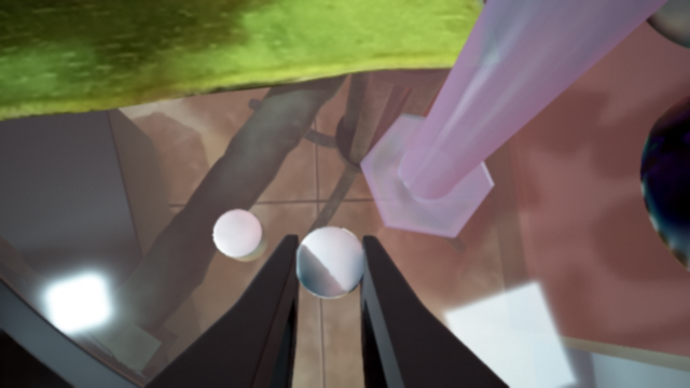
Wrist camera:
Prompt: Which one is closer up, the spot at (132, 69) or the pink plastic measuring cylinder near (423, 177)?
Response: The pink plastic measuring cylinder near (423, 177) is nearer the lens.

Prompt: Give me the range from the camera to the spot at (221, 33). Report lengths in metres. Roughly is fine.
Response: Maybe 0.19 m.

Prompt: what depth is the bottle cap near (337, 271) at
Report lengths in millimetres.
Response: Its depth is about 106 mm.

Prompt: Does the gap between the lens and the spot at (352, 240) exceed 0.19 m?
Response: no

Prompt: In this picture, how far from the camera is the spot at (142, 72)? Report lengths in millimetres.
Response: 184 mm.

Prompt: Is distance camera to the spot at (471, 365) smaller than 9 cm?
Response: yes

